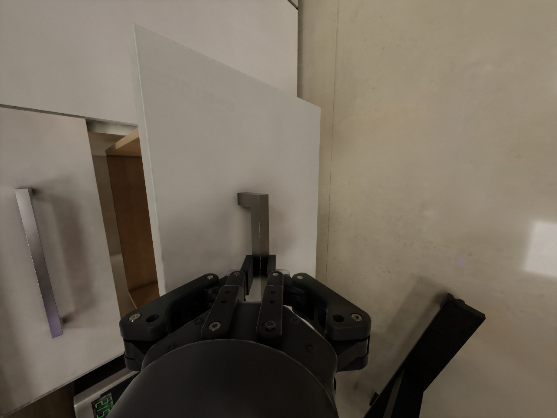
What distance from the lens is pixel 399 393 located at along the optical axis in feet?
1.63

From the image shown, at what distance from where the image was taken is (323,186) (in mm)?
782

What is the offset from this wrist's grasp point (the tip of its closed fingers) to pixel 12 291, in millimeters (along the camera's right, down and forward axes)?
(-383, 68, 98)

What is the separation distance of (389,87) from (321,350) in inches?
28.73

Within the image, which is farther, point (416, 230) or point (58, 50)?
point (416, 230)

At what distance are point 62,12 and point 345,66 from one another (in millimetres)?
694

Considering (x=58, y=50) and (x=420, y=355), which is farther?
(x=420, y=355)

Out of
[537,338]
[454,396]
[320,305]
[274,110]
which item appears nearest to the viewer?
[320,305]

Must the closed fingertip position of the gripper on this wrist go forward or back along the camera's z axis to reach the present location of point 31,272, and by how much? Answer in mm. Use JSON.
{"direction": "forward", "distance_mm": 109}

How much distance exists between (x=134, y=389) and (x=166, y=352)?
0.04 meters

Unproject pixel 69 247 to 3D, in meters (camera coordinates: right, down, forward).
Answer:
(-0.355, 0.066, 0.327)

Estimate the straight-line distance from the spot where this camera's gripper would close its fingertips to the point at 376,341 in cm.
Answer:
78.1

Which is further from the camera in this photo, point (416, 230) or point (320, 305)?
point (416, 230)

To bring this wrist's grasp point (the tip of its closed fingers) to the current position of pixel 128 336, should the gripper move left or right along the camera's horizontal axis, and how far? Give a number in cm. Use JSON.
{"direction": "left", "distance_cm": 5.8}

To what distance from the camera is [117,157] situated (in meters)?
0.49

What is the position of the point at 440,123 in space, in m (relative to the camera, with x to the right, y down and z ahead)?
(0.433, -0.229, 0.515)

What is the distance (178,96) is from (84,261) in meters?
0.38

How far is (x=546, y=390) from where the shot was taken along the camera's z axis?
0.45m

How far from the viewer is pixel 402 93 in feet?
1.85

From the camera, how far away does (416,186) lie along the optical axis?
22.42 inches

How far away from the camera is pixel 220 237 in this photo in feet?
0.59

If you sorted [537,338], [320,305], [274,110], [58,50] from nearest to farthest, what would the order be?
[320,305]
[274,110]
[58,50]
[537,338]

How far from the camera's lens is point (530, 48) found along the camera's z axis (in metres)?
0.40

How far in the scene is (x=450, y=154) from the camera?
1.673 ft

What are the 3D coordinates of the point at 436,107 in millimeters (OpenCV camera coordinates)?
(422, -271, 517)

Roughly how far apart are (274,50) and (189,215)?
2.190ft

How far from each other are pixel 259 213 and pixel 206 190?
0.158 feet
